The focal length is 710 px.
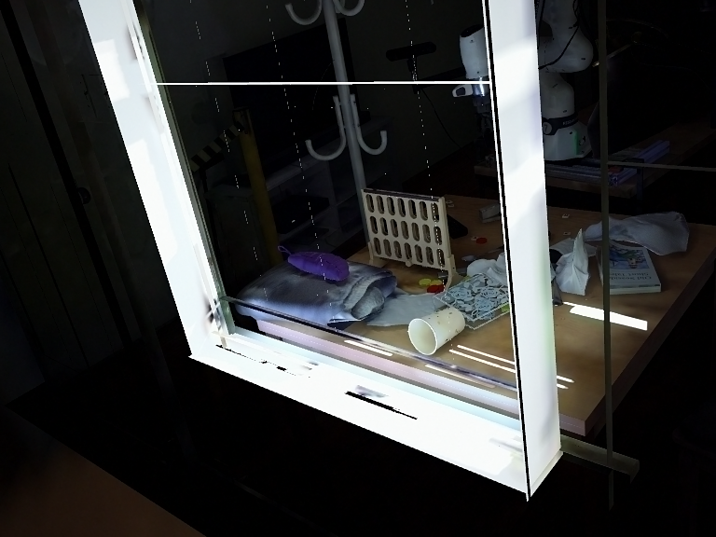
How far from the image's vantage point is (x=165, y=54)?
3.302 meters

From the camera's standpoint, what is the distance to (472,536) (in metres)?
2.035

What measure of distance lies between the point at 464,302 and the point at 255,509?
1.039 m

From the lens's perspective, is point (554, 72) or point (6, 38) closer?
point (554, 72)

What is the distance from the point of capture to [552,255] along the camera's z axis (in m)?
1.867

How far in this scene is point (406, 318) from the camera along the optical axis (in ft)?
5.565

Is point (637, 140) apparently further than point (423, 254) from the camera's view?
No

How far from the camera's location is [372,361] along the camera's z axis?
1615 millimetres

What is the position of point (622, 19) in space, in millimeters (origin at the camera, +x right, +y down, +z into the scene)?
(425, -401, 1141)

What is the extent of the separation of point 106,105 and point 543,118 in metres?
1.902

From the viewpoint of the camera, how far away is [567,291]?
1702 mm

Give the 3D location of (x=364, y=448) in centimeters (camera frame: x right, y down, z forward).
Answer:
(2.4, 62.3, 245.3)

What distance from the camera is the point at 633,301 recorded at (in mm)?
1621

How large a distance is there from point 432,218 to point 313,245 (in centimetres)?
201.7

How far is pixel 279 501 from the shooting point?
2.295 meters

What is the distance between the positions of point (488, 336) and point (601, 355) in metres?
0.251

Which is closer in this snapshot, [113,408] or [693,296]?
[693,296]

